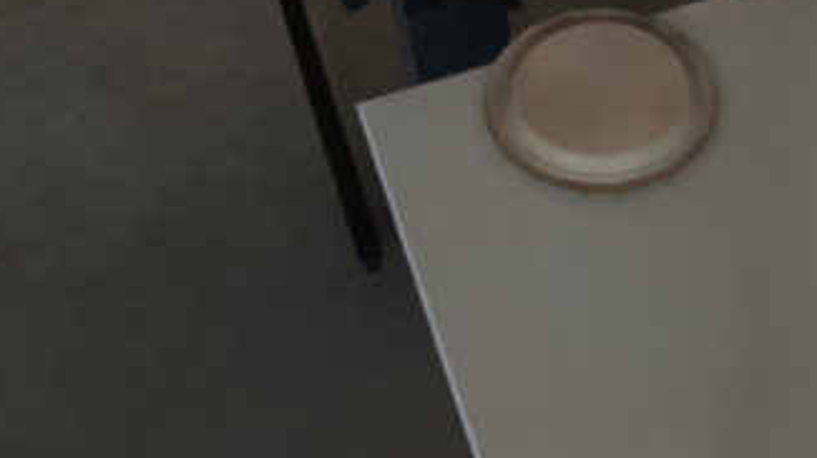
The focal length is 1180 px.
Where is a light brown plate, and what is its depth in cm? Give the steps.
Pixel: (574, 86)
Edges: (482, 99), (718, 99)
Apparent size = 718 - 482 = 236 px
Actual size: about 23.0 cm
Depth = focal length * actual size / apparent size = 1180 * 23.0 / 236 = 115.0 cm
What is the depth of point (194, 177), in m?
2.114
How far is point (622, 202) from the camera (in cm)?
110.1
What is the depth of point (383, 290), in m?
1.939
